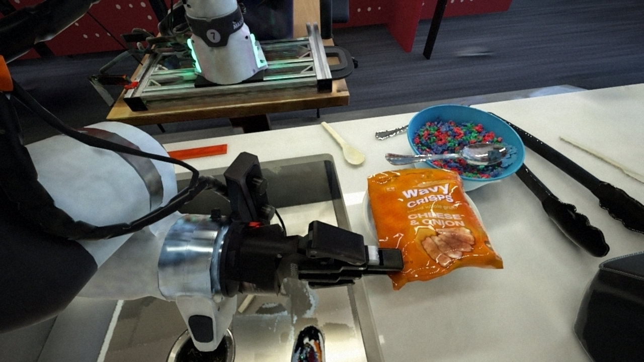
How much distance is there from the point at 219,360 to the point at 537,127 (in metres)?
0.756

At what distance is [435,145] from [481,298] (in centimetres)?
24.2

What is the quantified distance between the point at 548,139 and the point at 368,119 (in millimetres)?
348

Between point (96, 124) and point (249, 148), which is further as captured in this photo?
point (249, 148)

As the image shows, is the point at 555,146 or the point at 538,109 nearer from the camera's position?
the point at 555,146

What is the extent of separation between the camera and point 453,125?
464mm

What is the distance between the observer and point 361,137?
0.514 m

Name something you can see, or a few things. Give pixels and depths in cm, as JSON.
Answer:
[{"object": "disposable knife", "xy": [612, 162], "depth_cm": 44.8}, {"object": "orange packet", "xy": [444, 238], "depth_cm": 27.1}, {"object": "metal spoon", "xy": [480, 149], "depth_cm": 42.2}, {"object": "blue bowl", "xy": [496, 127], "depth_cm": 43.8}]

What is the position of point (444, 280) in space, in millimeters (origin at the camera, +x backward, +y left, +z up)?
(-338, -163, -132)

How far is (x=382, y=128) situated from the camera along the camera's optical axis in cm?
52.7

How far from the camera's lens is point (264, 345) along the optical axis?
0.447 m

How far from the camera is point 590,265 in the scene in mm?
344

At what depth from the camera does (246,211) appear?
302 mm

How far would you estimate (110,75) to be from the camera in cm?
61.6

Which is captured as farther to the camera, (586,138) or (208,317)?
(586,138)

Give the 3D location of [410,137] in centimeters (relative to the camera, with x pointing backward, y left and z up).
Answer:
(-43.7, -15.3, 7.5)

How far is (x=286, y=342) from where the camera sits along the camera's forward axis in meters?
0.448

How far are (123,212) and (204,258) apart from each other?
74 millimetres
